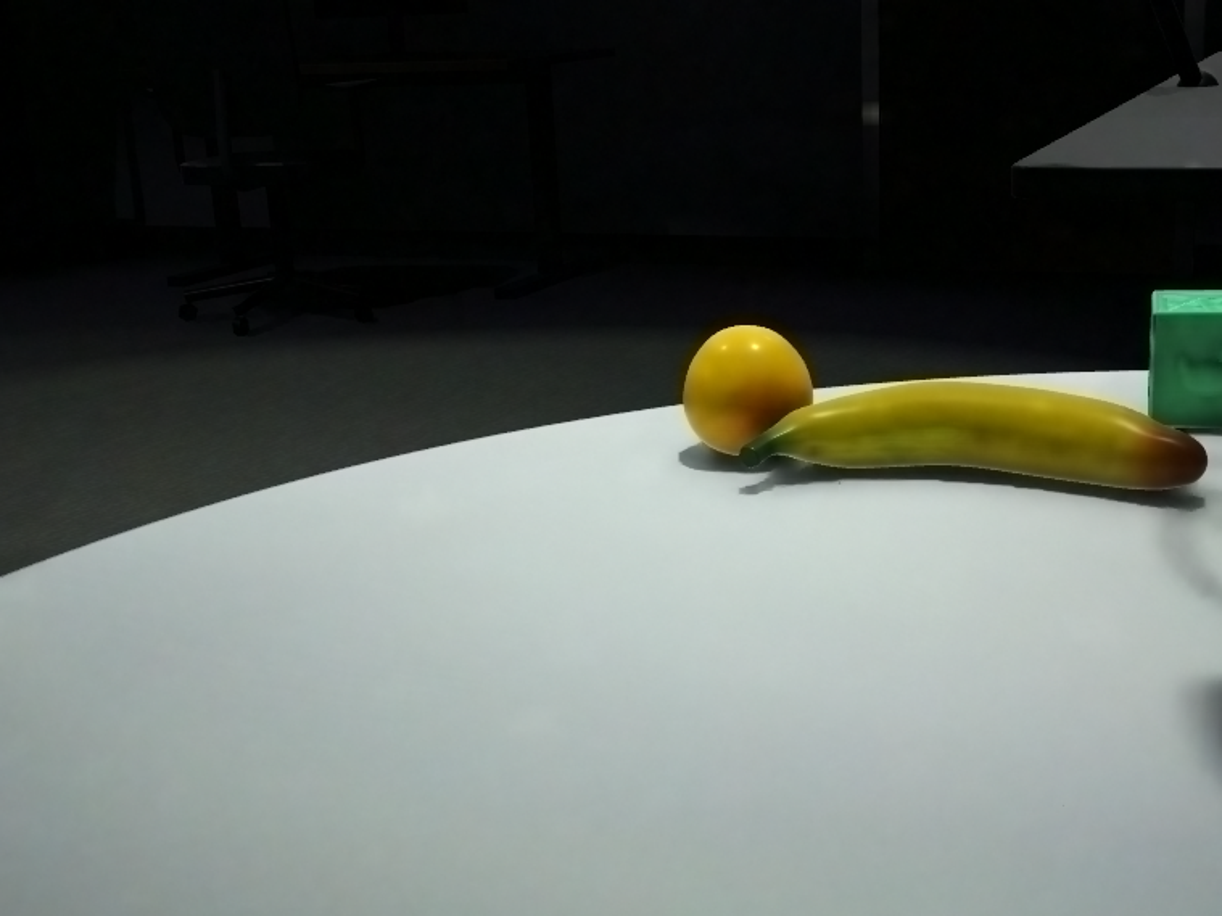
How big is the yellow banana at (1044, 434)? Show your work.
Physical size ≈ 17.0 cm
Endpoints: (781, 419), (1202, 444)
Size in the image = √((1202 - 781)² + (444 - 419)²) = 422 px
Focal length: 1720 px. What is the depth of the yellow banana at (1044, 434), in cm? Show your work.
Distance from the camera = focal length · physical size / size in the image = 1720 · 17.0 / 422 = 69.3 cm
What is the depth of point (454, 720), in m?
0.508
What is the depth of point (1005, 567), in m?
0.612
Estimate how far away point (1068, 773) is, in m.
0.456
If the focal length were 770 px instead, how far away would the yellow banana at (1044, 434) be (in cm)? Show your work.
Distance from the camera = focal length · physical size / size in the image = 770 · 17.0 / 422 = 31.0 cm
